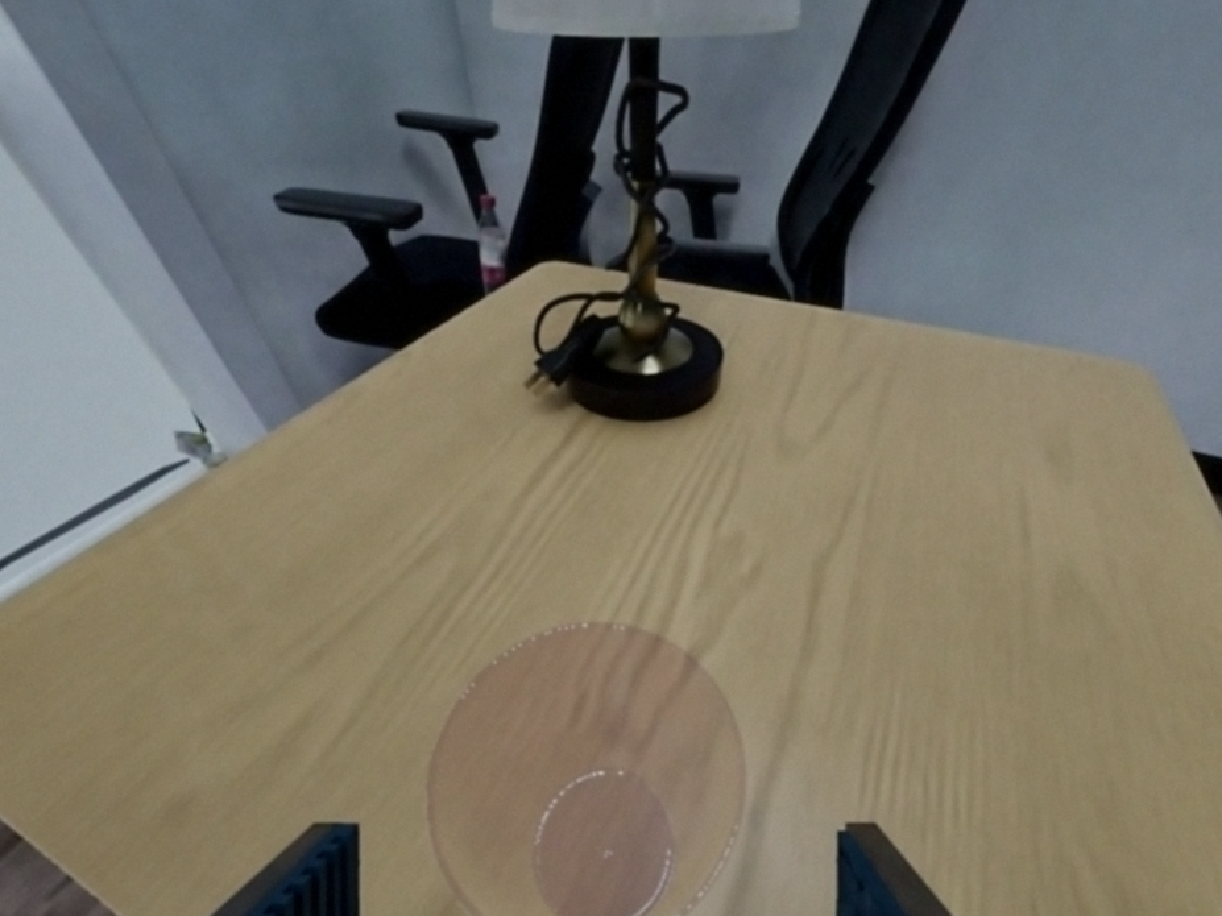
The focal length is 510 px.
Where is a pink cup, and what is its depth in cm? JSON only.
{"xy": [616, 791], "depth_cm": 20.1}
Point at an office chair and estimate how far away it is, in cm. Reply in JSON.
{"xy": [887, 77], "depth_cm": 92.1}
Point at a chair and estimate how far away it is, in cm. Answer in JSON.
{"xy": [392, 290], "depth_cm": 101.9}
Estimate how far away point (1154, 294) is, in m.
1.20
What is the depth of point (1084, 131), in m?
1.07
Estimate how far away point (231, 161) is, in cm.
102.7
